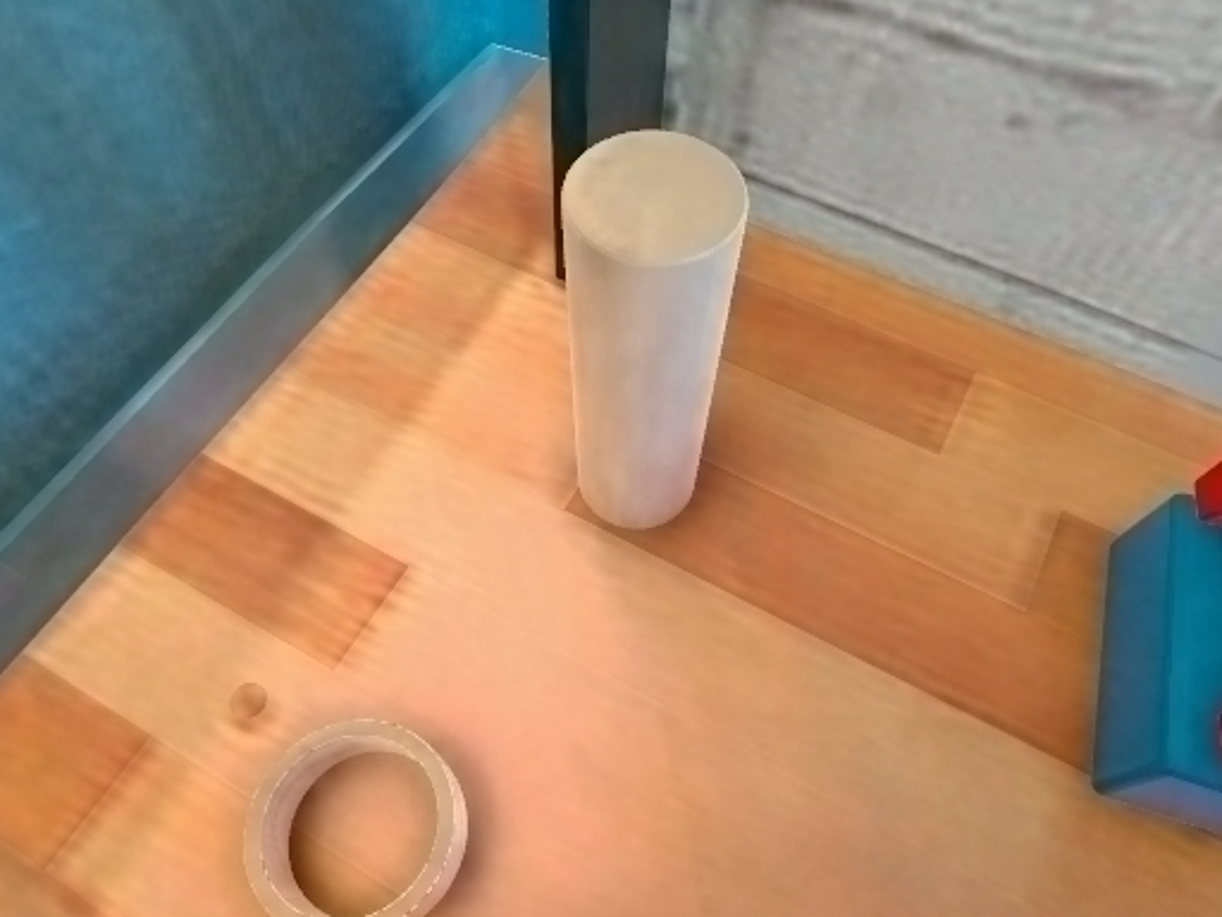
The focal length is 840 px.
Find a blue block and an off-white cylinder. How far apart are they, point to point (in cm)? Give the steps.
Blue block: pixel (1156, 729), depth: about 15.7 cm
Off-white cylinder: pixel (655, 364), depth: about 14.3 cm
Gap in the image plane: about 11.5 cm
Depth gap = 15.7 - 14.3 = 1.4 cm
Total distance = sqrt(gap in the image plane^2 + depth gap^2) = sqrt(11.5^2 + 1.4^2) = 11.6 cm
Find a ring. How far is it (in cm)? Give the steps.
Location: (270, 853)
Opposite edges: (279, 759), (429, 909)
Span in the image = sqrt((429 - 279)^2 + (909 - 759)^2) = 212 px
True span: about 4.1 cm
Depth = focal length * true span / span in the image = 840 * 4.1 / 212 = 16.2 cm
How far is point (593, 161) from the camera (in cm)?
13.1
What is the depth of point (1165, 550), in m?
0.173
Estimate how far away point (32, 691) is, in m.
0.184
